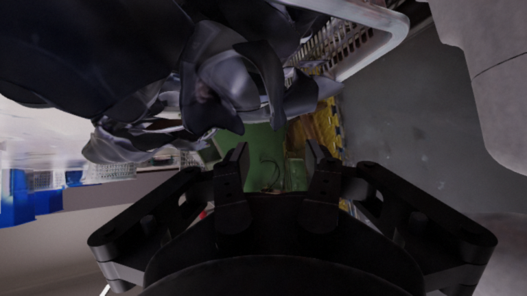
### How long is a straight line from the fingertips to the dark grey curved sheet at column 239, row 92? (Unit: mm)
176

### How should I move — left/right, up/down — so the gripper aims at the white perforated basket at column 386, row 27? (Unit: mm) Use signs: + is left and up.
-138, +108

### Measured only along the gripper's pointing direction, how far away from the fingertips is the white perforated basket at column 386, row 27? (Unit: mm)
165

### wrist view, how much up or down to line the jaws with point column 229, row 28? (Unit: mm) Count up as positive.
+101

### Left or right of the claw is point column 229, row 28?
left

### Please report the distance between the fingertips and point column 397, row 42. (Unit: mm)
281

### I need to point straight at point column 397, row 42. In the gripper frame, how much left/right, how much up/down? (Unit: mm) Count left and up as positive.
-173, +94

